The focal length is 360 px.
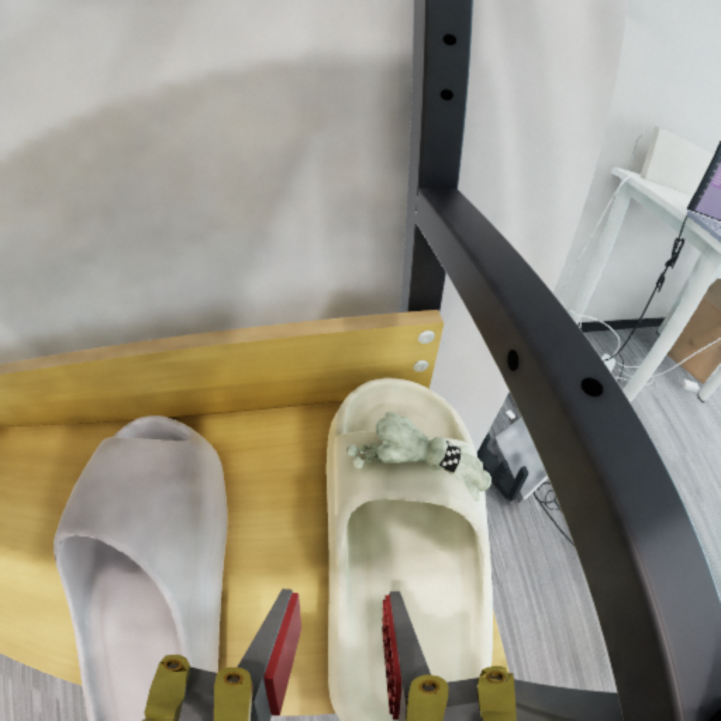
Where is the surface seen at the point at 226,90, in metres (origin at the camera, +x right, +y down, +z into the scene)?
(-0.080, -0.160, 0.164)

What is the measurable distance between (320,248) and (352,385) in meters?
0.11

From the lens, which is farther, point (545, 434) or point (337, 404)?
point (337, 404)

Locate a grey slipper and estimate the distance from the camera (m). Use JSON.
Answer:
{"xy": [175, 502], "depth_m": 0.183}

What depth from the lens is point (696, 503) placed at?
815 mm

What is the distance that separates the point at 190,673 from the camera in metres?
0.07

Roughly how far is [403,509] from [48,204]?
1.088ft

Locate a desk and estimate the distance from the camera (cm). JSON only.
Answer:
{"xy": [665, 196], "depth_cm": 69.2}

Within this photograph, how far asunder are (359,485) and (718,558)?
1.44 m

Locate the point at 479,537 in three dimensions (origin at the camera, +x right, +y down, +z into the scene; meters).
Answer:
(0.062, 0.091, 0.166)

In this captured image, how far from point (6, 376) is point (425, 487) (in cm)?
35.2

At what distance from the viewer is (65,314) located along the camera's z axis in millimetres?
252

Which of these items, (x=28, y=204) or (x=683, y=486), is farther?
(x=683, y=486)

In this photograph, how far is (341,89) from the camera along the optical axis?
0.17m

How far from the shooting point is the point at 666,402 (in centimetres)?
112.5

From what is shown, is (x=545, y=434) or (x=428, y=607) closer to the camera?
(x=545, y=434)

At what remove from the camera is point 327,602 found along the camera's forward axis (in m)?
0.19

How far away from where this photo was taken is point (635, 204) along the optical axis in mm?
955

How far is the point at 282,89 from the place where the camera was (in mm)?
170
